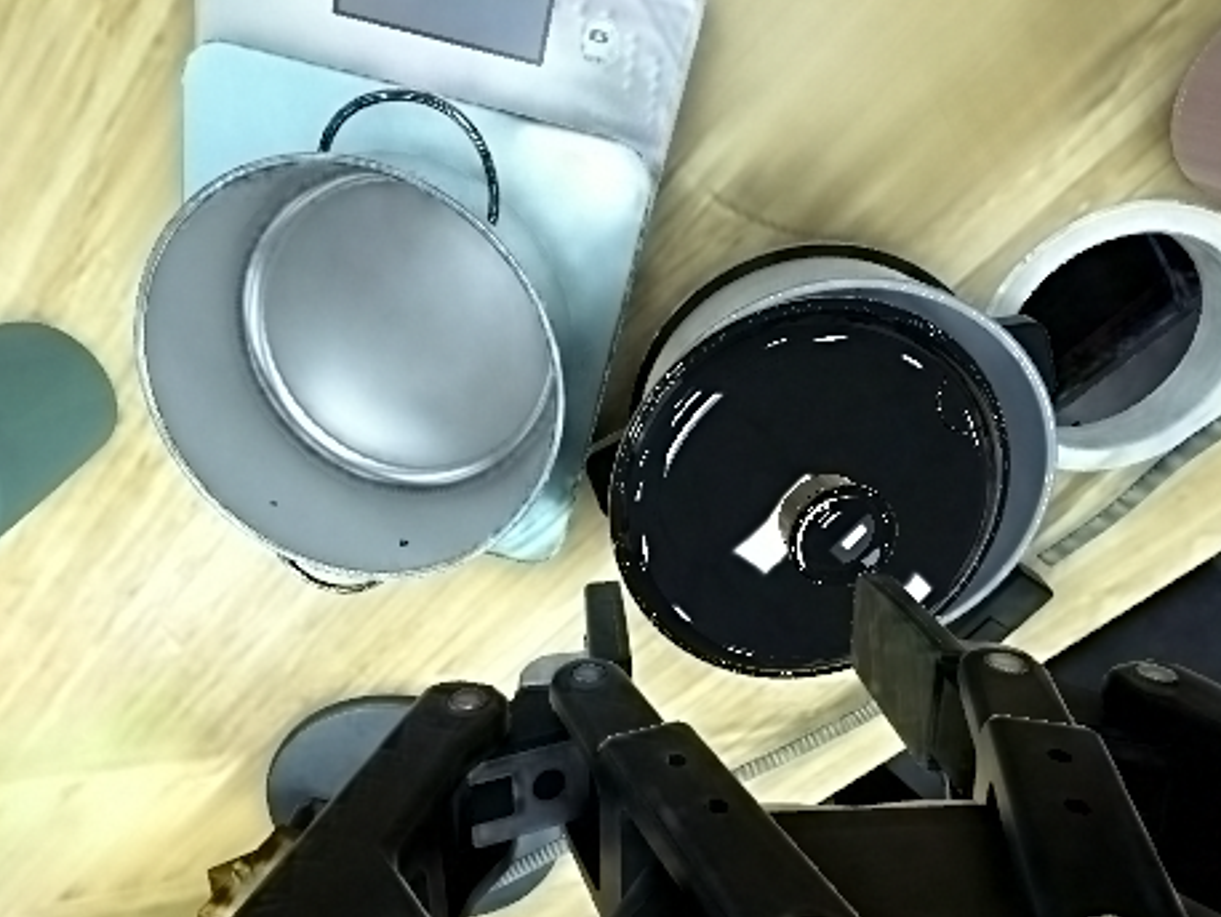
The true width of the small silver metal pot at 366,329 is 0.123 meters.
